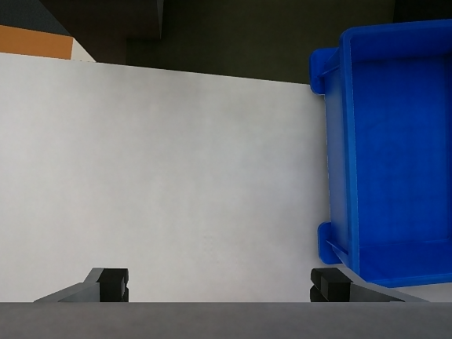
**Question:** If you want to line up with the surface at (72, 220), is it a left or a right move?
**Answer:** left

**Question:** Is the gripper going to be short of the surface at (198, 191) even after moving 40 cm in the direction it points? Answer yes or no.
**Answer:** no

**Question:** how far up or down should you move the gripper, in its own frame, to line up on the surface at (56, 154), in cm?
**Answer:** 4.0 cm up

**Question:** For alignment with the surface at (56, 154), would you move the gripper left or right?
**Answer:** left

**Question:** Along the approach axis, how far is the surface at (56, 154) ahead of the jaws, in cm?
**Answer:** about 22.7 cm

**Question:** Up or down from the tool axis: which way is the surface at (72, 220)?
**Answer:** down

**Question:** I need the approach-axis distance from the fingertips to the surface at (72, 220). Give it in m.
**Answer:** about 0.225 m

